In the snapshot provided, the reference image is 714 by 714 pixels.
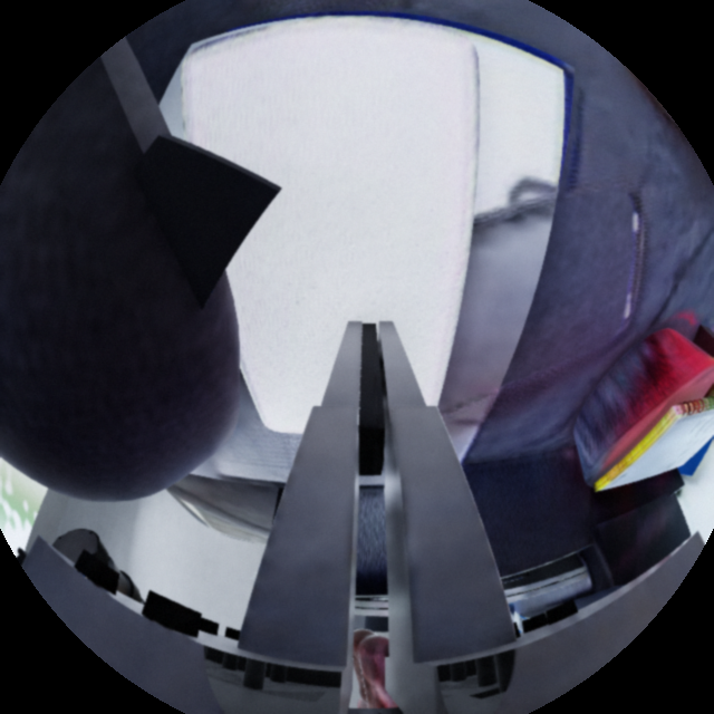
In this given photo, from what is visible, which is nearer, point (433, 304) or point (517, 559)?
point (433, 304)

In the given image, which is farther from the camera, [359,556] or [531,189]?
[359,556]

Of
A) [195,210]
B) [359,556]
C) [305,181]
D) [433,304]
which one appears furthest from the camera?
[359,556]

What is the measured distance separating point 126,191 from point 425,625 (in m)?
0.06

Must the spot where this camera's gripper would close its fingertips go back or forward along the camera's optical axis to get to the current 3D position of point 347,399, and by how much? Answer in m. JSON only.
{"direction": "back", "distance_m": 0.037}

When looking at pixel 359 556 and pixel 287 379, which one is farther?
pixel 359 556

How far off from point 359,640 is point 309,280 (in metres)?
0.19

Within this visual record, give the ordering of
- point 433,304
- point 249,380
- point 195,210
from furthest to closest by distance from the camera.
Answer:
1. point 249,380
2. point 433,304
3. point 195,210

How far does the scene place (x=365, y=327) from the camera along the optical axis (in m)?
0.08

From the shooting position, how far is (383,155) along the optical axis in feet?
0.17

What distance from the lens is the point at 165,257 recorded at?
35 mm

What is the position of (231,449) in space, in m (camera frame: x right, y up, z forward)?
(-0.071, -0.052, 0.137)

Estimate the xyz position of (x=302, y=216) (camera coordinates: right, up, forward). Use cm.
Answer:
(-1.3, 3.5, 6.1)

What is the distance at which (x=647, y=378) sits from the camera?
0.09m

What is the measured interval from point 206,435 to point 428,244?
0.08m

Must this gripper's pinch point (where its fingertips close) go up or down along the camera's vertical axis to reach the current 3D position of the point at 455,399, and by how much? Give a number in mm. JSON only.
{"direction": "down", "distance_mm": 24}

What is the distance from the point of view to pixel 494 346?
0.10m

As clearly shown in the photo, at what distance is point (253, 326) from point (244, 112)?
6.2 cm

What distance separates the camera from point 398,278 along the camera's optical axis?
0.07 m

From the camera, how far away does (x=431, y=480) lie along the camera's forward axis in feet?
0.09

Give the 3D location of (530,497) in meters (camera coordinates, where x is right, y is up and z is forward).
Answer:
(0.121, -0.098, 0.146)

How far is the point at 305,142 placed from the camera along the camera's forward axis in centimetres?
4.9

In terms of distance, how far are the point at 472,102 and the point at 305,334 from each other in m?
0.08

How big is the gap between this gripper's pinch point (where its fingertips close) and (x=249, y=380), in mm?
48

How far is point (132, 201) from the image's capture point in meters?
0.03

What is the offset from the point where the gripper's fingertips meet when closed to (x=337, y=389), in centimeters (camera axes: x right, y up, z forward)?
(-0.8, -1.1, -3.4)

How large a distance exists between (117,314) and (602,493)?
0.903 feet
